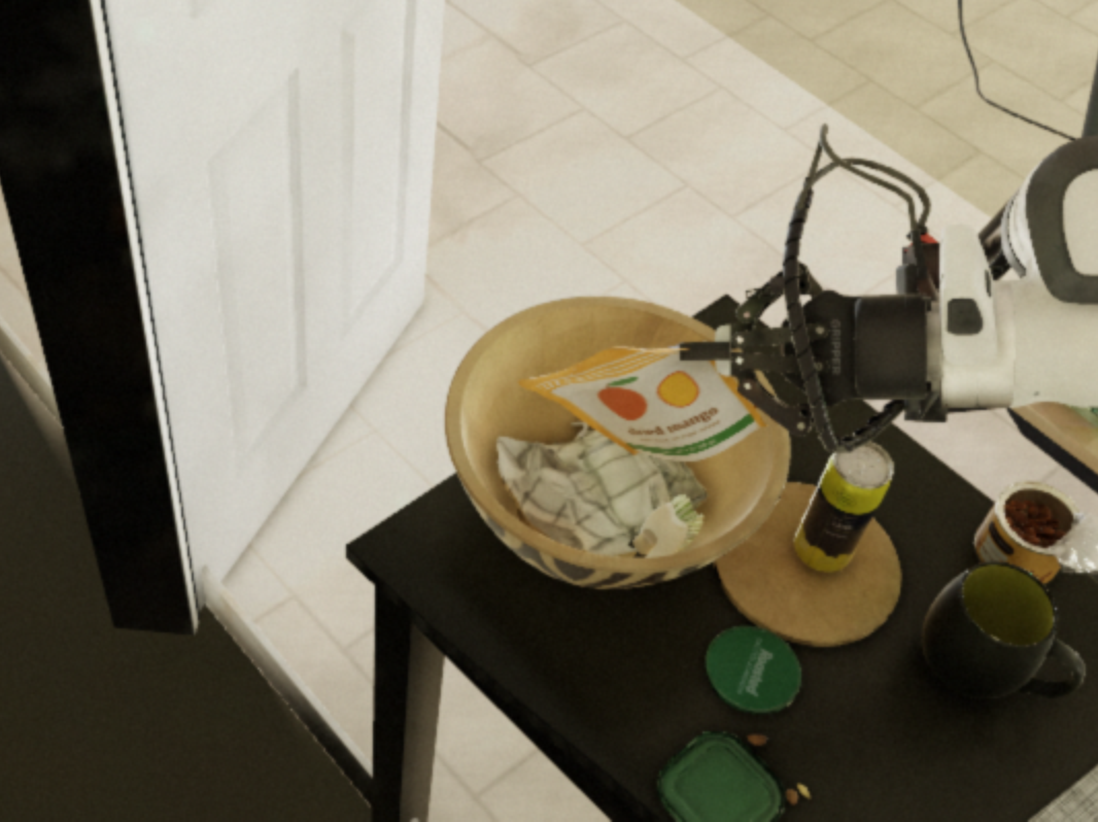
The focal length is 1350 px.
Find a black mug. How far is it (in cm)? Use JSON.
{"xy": [989, 645], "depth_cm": 114.8}
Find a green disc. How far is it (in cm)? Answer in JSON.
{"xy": [769, 674], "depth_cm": 122.4}
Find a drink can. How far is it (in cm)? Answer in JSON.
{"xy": [868, 468], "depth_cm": 120.0}
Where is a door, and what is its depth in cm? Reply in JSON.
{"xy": [310, 186], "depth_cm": 180.6}
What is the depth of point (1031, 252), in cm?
90.4
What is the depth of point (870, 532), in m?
1.329
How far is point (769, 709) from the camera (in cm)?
120.1
